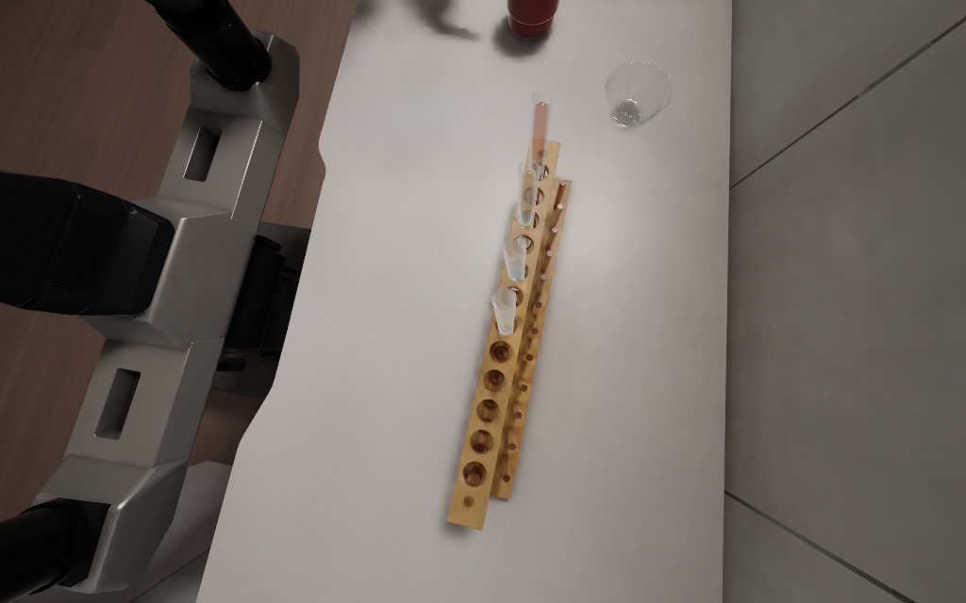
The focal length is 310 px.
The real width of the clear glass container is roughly 88 millimetres.
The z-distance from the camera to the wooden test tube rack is 362 millimetres.
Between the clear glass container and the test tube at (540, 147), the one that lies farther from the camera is the clear glass container.
